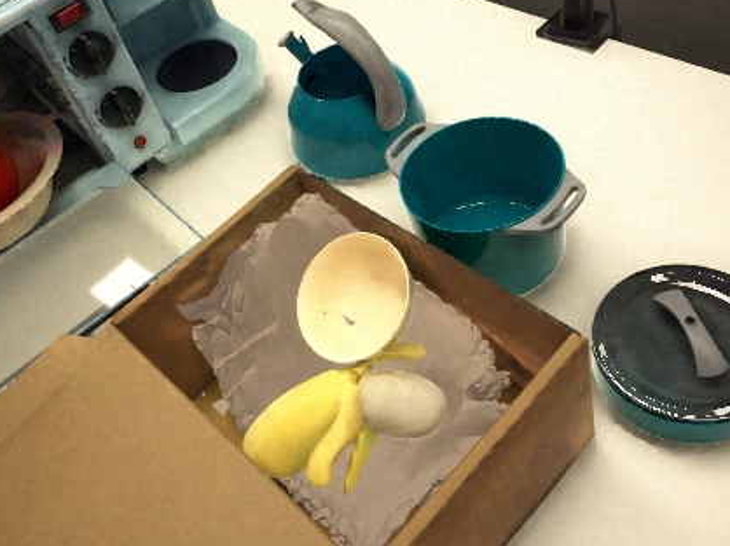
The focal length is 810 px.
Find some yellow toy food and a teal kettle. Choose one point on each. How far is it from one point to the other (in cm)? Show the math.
Yellow toy food: at (316, 431), depth ≈ 46.6 cm
Teal kettle: at (329, 119), depth ≈ 65.6 cm
Offset across the image ≈ 20.8 cm
Depth offset = 65.6 - 46.6 = 19.0 cm
Total distance = √(offset across the image² + depth offset²) = √(20.8² + 19.0²) = 28.2 cm
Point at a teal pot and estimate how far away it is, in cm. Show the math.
Location: (453, 196)
Edges: (401, 136), (565, 232)
Size in the image = √((565 - 401)² + (232 - 136)²) = 190 px
True size ≈ 13.7 cm
Depth = focal length · true size / size in the image = 810 · 13.7 / 190 = 58.4 cm
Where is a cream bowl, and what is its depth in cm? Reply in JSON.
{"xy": [386, 278], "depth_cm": 52.4}
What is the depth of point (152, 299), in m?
0.499
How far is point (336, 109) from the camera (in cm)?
65.1
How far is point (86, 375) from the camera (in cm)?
47.1
